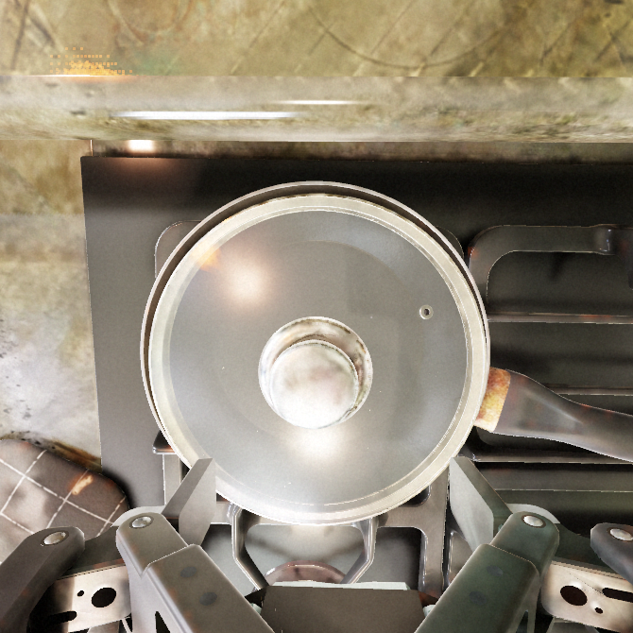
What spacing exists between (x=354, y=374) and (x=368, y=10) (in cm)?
14.3

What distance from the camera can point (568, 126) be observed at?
158 millimetres

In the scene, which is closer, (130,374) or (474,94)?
(474,94)

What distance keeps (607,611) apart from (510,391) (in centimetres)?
15.6

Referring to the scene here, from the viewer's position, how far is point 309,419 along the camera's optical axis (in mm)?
191

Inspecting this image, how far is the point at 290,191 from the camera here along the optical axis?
0.747ft

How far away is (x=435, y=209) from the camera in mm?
315

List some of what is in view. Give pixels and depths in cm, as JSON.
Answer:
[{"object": "glass lid", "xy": [248, 337], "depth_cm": 21.8}]

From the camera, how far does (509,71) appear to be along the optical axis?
0.15 meters

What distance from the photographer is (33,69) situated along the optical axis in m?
0.15

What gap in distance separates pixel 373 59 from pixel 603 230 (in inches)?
9.12

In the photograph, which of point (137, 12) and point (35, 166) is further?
point (35, 166)

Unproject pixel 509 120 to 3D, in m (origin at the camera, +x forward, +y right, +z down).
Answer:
(0.156, 0.074, -0.075)

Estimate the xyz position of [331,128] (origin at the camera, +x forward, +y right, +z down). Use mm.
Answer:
(163, 6, -74)

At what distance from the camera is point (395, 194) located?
314mm

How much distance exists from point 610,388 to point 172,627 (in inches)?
12.12

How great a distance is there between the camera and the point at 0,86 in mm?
155

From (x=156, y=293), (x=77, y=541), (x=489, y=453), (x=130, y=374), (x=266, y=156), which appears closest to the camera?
(x=77, y=541)
